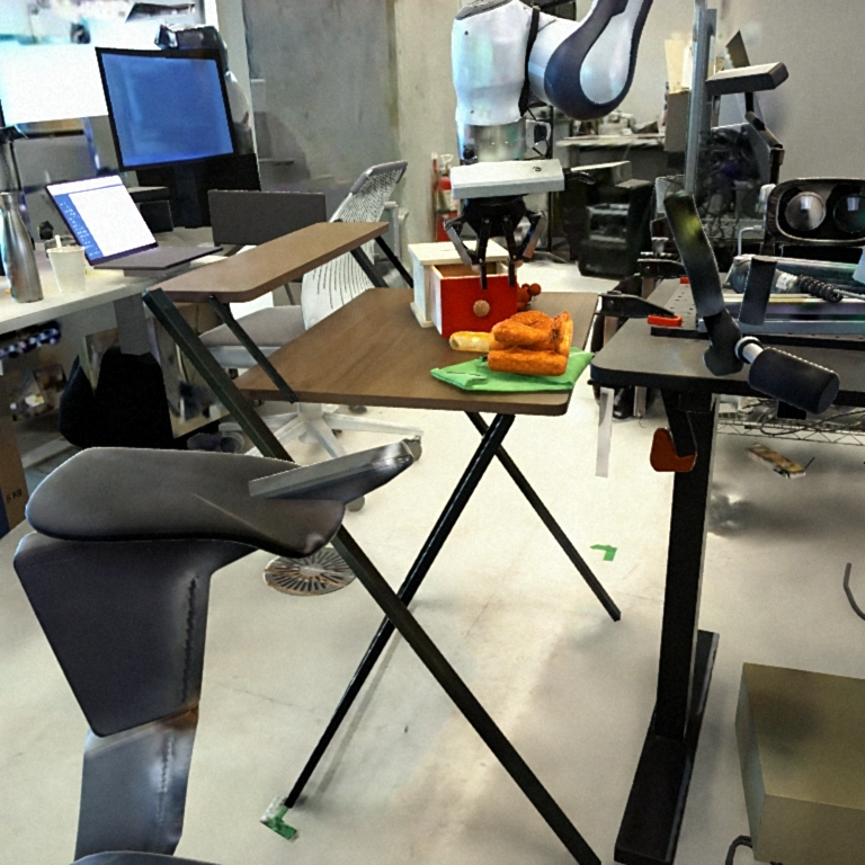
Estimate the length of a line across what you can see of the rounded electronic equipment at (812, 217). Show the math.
Actual size ≈ 9.7 cm
Opposite edges: (812, 177), (812, 246)
Size in the image = 246 − 177 = 69 px
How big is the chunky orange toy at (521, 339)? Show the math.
Actual size ≈ 10.2 cm
Opposite edges: (490, 337), (570, 344)
Size in the image = √((570 − 490)² + (344 − 337)²) = 80 px
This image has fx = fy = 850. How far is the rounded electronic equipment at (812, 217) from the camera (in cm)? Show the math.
Distance from the camera = focal length × actual size ÷ size in the image = 850 × 9.7 ÷ 69 = 119.5 cm
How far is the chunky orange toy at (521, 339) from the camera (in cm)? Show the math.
Distance from the camera = focal length × actual size ÷ size in the image = 850 × 10.2 ÷ 80 = 108.4 cm
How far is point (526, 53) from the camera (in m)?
1.01
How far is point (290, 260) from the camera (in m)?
1.25
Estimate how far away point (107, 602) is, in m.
0.60
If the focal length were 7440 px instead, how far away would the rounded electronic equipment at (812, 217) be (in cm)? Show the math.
Distance from the camera = focal length × actual size ÷ size in the image = 7440 × 9.7 ÷ 69 = 1045.9 cm
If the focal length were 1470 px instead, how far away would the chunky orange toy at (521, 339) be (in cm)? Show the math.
Distance from the camera = focal length × actual size ÷ size in the image = 1470 × 10.2 ÷ 80 = 187.4 cm
